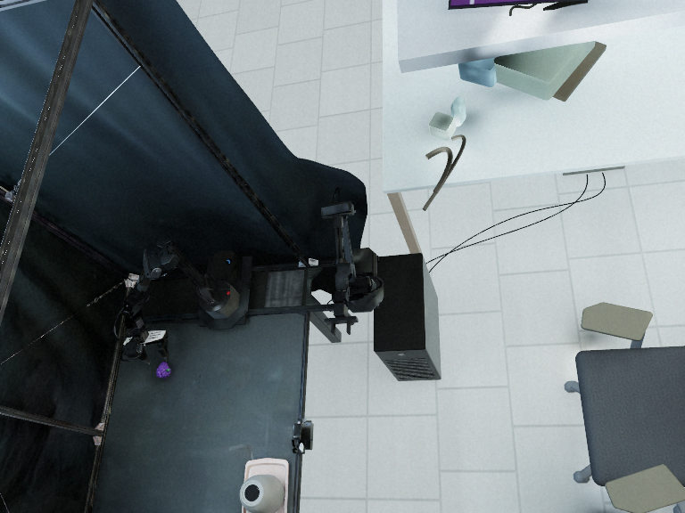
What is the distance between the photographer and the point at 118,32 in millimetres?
1156

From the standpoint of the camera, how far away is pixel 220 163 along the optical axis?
61.54 inches

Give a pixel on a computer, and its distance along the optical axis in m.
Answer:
[402, 327], 2.253 m

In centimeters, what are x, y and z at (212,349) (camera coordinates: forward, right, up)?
(214.2, -47.2, -33.9)

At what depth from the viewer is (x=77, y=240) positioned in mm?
2052

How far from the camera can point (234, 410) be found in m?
2.02

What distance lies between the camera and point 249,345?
2.11m

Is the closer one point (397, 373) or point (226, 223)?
point (226, 223)

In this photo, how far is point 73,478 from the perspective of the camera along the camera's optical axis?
1.99 metres

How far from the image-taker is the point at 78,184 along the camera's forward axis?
1.78 metres

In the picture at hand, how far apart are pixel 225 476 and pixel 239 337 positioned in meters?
0.47

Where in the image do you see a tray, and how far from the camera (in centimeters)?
[280,470], 189.0 centimeters

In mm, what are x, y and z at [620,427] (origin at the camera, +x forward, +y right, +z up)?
(1971, 929, -571)

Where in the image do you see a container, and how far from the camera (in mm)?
(268,496), 1774 mm

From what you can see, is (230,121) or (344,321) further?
(344,321)

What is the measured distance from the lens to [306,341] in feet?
6.75

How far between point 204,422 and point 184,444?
10.0cm

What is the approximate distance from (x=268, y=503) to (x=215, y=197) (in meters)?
0.97

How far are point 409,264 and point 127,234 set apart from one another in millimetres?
1067
